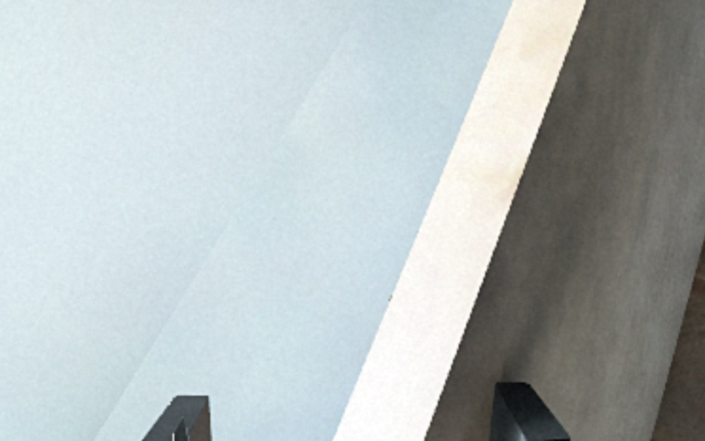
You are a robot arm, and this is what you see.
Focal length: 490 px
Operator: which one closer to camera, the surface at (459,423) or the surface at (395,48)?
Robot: The surface at (459,423)
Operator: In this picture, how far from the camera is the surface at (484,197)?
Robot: Around 0.092 meters
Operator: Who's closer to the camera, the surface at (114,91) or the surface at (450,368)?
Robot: The surface at (450,368)
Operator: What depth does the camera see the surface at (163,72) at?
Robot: Around 0.664 meters
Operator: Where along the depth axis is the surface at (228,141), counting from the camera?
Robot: Around 0.725 meters
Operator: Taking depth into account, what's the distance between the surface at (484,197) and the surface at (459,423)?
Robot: Around 0.042 meters
